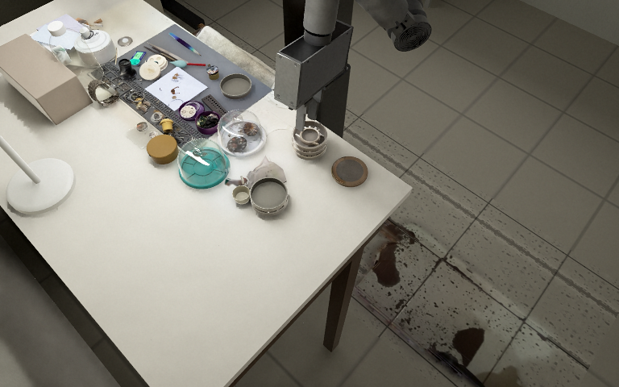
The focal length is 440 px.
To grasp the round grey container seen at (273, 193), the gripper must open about 69 millimetres.
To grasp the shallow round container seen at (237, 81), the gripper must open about 68 millimetres.
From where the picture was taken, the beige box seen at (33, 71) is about 875 millimetres away.
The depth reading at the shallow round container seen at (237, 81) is 970 millimetres.
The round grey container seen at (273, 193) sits 799 millimetres from the camera.
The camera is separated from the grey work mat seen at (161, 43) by 1040 millimetres.
